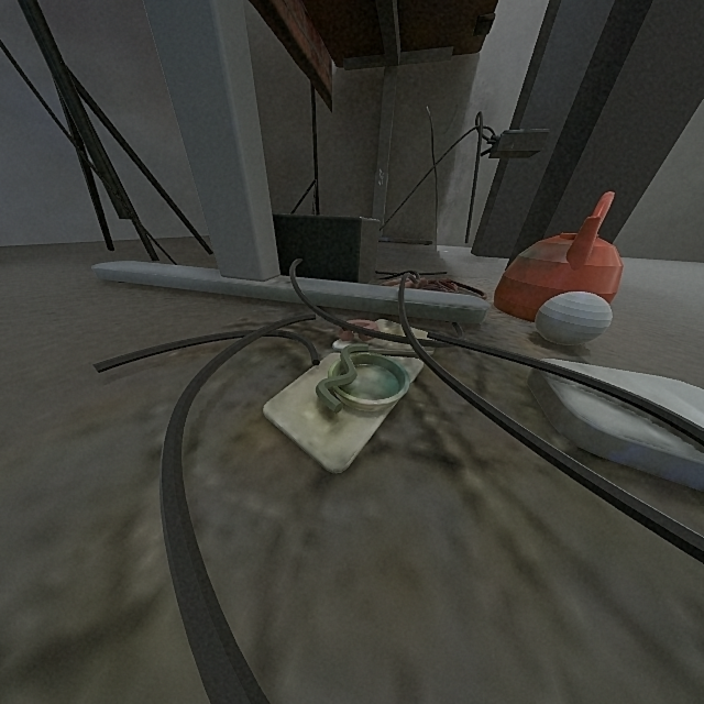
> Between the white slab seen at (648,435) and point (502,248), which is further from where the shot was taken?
point (502,248)
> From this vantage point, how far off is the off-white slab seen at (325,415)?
5.3 inches
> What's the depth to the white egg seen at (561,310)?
8.7 inches
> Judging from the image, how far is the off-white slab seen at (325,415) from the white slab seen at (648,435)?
7.2 inches
